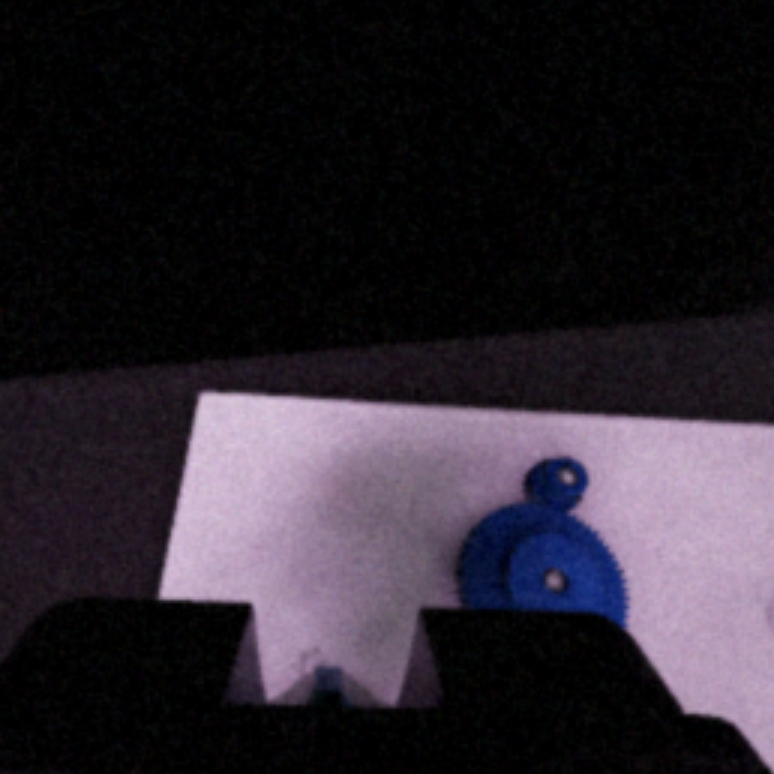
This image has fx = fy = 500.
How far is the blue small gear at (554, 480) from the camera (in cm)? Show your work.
Actual size ~ 2.3 cm
Edges: (528, 472), (584, 490)
Size in pixels = sqrt((584 - 528)**2 + (490 - 472)**2) = 59 px
Depth = focal length * actual size / size in pixels = 500 * 2.3 / 59 = 19.5 cm
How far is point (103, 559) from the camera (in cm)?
19.7
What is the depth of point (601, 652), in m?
0.043
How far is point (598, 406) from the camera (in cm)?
23.7
